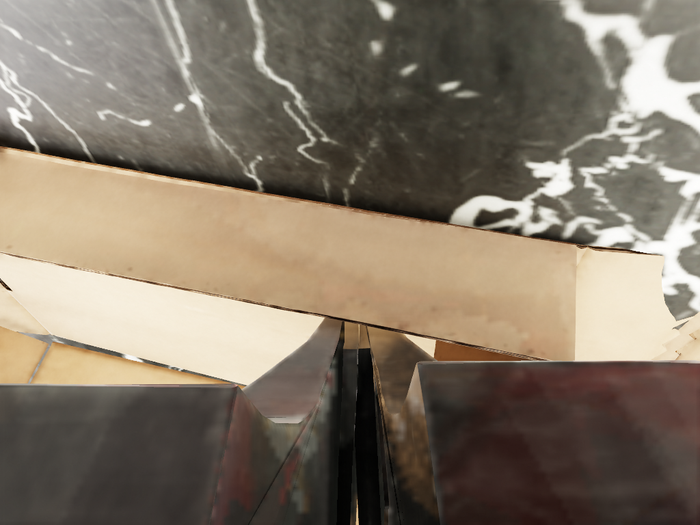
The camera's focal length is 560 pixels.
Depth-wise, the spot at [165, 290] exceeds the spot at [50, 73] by 62mm.
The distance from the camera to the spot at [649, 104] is 95mm.
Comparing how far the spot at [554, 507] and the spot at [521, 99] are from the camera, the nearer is the spot at [554, 507].
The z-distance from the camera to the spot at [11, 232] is 130mm.
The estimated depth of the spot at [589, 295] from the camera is 136mm.
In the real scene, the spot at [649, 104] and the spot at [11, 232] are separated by 136mm, point to point.
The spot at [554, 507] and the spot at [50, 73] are 135mm apart.
